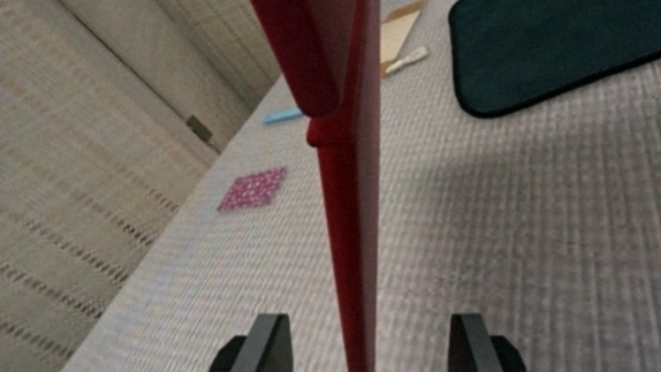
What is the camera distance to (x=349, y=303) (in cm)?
6.8

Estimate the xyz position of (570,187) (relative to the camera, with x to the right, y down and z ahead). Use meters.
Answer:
(0.162, 0.001, 0.245)

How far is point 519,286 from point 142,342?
14.44 inches

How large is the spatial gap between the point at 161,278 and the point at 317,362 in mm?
279

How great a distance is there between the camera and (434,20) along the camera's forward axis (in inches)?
21.53

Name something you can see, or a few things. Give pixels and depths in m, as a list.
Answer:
- pink patterned card (240, 196): 0.509 m

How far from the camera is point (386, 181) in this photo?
365 mm

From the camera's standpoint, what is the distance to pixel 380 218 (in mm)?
336

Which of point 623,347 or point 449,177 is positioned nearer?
point 623,347

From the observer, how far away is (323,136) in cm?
4.5

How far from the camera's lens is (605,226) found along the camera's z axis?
0.704ft

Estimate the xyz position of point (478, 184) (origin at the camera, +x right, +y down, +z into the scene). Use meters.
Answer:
(0.117, -0.001, 0.295)

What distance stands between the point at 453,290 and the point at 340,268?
0.21 m

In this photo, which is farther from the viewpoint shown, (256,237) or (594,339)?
(256,237)

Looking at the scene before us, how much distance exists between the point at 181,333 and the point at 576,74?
42.1 centimetres

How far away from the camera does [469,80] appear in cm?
38.8

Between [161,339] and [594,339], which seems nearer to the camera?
[594,339]

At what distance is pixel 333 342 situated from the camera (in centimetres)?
27.9
